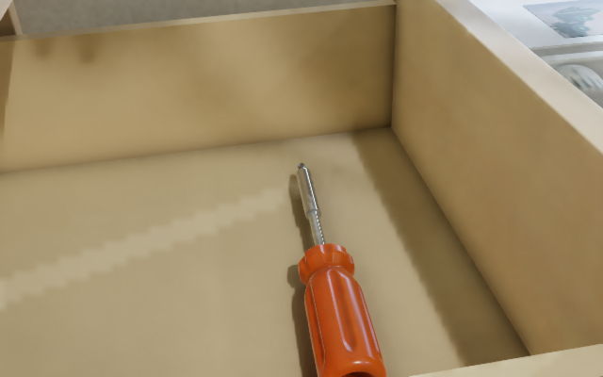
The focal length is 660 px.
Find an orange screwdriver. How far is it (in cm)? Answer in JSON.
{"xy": [326, 292], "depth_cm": 31.5}
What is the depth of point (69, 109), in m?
0.452
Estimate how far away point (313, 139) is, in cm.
49.4
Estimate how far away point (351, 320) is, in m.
0.298
